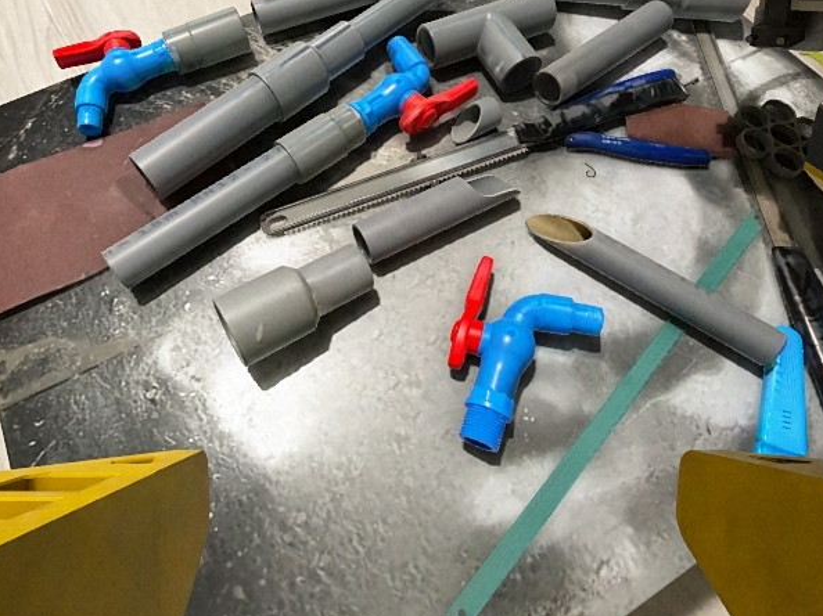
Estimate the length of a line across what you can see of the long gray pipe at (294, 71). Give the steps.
Real size ~ 4.0 cm
Edge pixels: (280, 51), (313, 100)
Size in pixels = sqrt((313 - 280)**2 + (100 - 51)**2) = 59 px
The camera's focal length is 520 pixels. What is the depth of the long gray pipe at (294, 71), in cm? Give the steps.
Depth = focal length * real size / size in pixels = 520 * 4.0 / 59 = 35.3 cm
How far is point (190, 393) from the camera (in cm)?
29.2
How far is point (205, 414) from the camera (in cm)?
28.7
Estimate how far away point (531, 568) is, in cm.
25.2
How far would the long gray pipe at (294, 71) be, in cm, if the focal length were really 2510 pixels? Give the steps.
Depth = focal length * real size / size in pixels = 2510 * 4.0 / 59 = 170.2 cm
